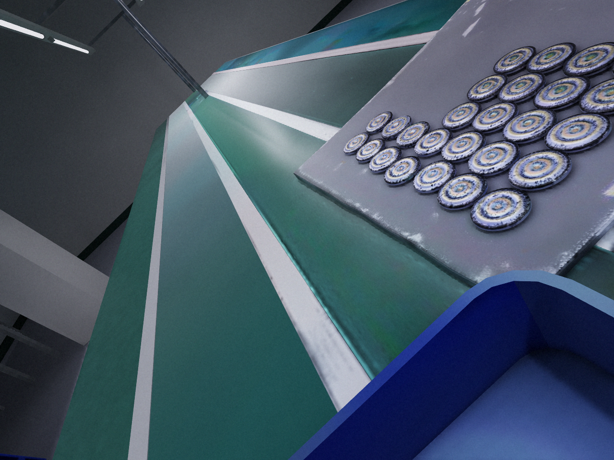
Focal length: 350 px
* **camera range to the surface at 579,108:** 33.0 cm
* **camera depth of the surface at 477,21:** 57.4 cm
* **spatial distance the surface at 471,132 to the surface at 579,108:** 9.6 cm
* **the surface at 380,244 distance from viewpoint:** 39.0 cm
